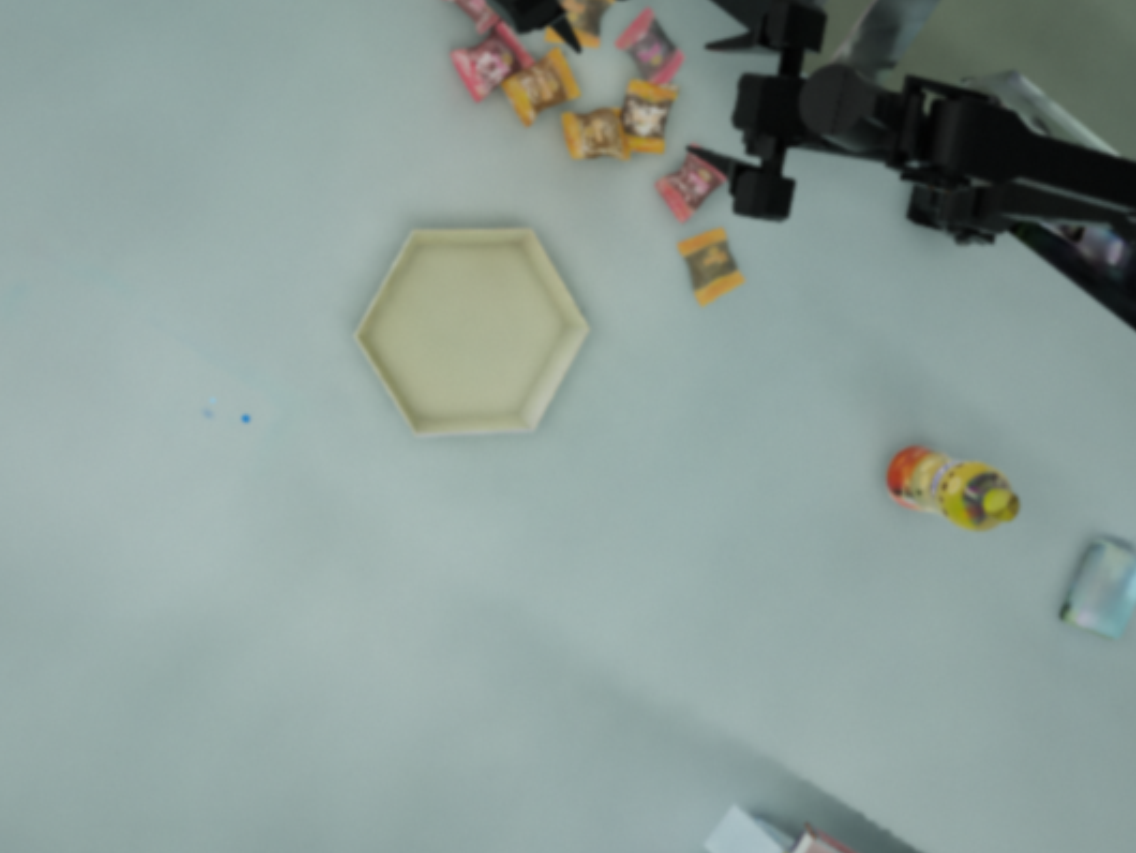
Any idea how wide the hexagonal bowl is, in m? -> 0.20 m
Depth estimate for the pink candy packet seen at column 487, row 63, please. Measure in m. -> 1.74 m
Please report the distance between the lens and the hexagonal bowl. Measure in m. -> 1.79 m
